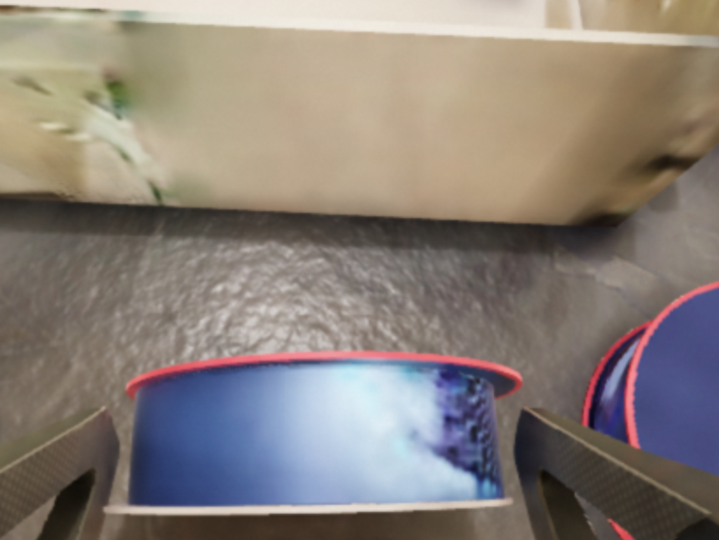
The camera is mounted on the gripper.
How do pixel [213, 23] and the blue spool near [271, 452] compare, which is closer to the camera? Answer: blue spool near [271, 452]
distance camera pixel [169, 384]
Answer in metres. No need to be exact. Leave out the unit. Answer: 0.12
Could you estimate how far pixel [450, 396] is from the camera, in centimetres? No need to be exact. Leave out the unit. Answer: 12
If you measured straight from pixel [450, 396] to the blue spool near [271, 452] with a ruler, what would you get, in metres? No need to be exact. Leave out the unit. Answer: 0.04
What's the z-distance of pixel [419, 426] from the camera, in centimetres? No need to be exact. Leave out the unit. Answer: 11
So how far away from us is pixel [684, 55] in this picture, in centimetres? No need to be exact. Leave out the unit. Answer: 15
